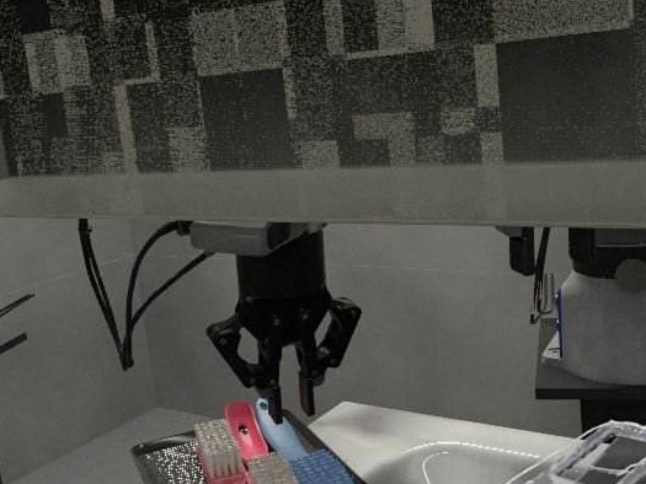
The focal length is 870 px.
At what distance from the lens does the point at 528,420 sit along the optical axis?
237.9cm

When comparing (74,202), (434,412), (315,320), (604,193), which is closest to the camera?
(604,193)

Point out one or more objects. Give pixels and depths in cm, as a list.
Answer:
- pink scrub brush (227, 474): 76.4 cm

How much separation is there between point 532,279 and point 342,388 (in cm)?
75.8

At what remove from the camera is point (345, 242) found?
8.523 ft

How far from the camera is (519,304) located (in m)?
2.31

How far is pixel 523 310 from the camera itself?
2.31m

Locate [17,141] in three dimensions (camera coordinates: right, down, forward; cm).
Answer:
(-19.6, -6.4, 55.7)

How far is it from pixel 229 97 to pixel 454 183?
0.16 metres

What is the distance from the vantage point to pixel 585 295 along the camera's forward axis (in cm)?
88.6

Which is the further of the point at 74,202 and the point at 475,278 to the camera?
the point at 475,278

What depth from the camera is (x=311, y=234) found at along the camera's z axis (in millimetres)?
703

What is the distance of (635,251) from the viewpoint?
0.84 meters

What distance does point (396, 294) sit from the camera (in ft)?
8.31

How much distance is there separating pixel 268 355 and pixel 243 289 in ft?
0.21

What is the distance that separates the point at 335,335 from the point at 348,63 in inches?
15.79

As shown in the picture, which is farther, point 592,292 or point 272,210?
point 592,292

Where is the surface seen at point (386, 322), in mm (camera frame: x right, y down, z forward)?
(190, 239, 2576)
